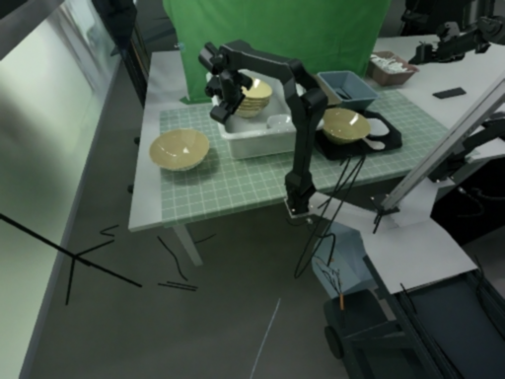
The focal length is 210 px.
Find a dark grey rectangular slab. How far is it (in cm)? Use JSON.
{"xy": [456, 90], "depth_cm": 127.3}
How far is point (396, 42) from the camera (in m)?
1.758
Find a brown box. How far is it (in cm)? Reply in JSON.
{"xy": [378, 77], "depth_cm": 129.1}
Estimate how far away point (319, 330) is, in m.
1.157
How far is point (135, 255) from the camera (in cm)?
137.6
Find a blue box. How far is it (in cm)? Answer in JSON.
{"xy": [358, 90], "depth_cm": 115.7}
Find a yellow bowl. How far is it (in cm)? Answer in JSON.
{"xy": [171, 154], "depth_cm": 85.2}
